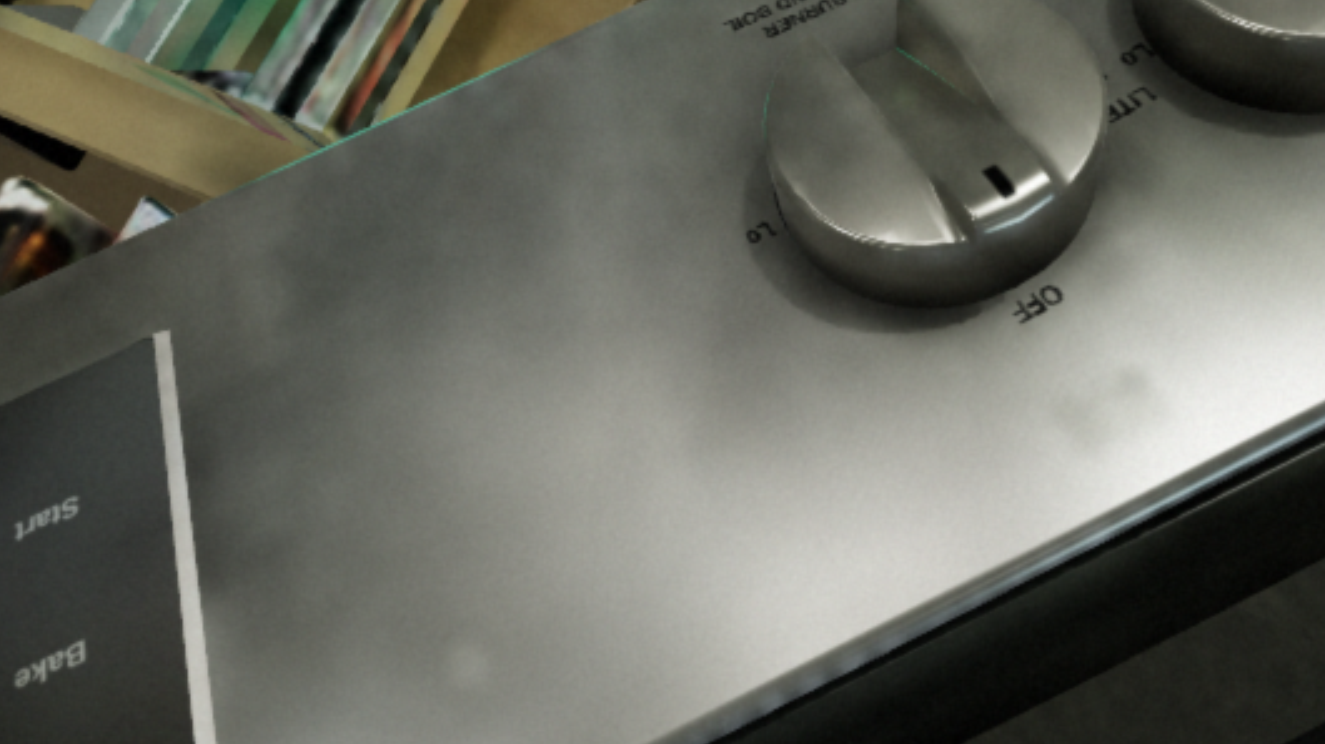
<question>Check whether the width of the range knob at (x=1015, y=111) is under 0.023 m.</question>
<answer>no</answer>
